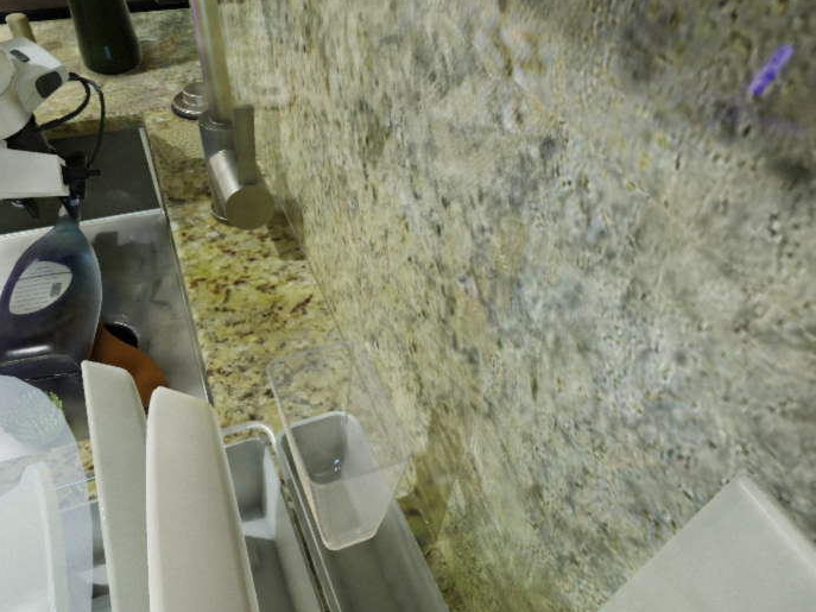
### Q: distance between the clear tub at <366, 433> and the blue bottle at <65, 271>?
54.8 centimeters

### How much length does the clear tub at <366, 433> have?
10.1 centimeters

### Nearer to camera: the blue bottle at <65, 271>, or the clear tub at <366, 433>?
the clear tub

